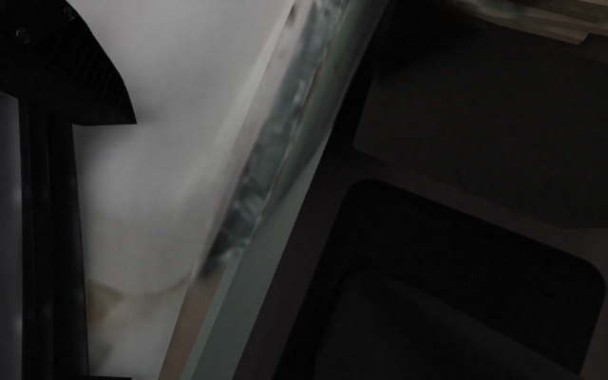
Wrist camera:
> what is distance of point (20,103) to the camera
(in centimetres) Number only.
13.7
> Give me the depth of point (65,225). (in centimetres) Number only.
15.3
> Depth check: is point (399,315) in front of point (23,12) from the camera's point of view?
No.
> How far into the scene is point (15,364), counting from the camera (centimetres)? Number only.
13.1
> what is distance of point (30,248) to the camera
(in centimetres) Number only.
13.7
> What is the distance between the camera and point (572,352) (centimetres)? Number only.
60.7
